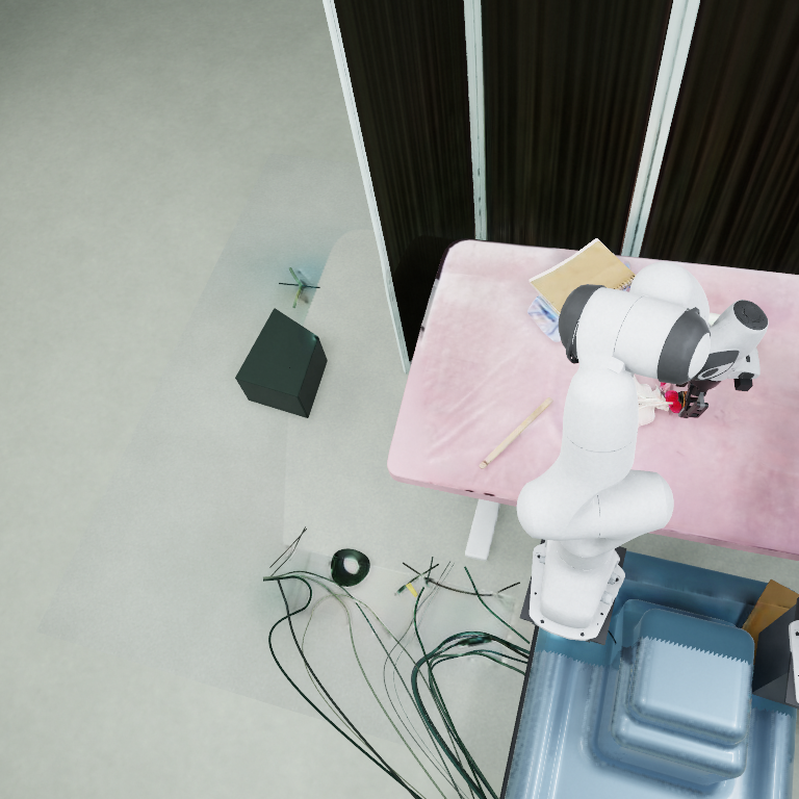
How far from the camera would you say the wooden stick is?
174 centimeters
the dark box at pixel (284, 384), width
26 centimeters
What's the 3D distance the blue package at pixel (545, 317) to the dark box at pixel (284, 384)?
106 centimeters
